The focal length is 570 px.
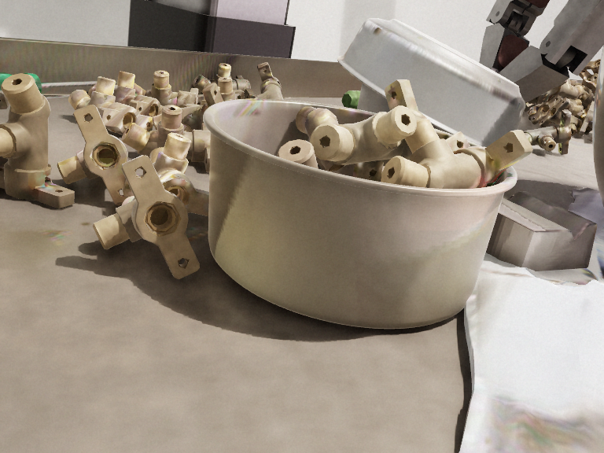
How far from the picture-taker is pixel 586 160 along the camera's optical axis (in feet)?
1.524

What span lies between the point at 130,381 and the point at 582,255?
0.574 feet

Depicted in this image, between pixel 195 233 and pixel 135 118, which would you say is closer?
pixel 195 233

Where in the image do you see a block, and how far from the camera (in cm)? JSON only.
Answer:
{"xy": [551, 226], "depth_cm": 20.9}

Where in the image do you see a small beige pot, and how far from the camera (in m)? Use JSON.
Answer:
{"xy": [282, 230], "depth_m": 0.152}

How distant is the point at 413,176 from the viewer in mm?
156

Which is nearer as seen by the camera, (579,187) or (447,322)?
(447,322)

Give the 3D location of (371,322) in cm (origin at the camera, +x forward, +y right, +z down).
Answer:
(15.9, 1.9, 2.6)

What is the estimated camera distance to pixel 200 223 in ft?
0.691

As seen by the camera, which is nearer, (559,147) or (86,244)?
(86,244)

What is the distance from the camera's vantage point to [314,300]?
0.157 metres

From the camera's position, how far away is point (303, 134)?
22.8 centimetres

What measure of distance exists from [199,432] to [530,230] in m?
0.139

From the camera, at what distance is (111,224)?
0.570 ft

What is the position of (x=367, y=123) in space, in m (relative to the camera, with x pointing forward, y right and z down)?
(0.170, 0.019, -0.031)

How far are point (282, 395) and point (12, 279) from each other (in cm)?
8.1

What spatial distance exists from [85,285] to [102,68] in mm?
257

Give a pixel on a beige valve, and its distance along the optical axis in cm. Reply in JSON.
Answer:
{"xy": [30, 111], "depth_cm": 19.2}

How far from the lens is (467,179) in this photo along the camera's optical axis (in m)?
0.167

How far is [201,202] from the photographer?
211 millimetres
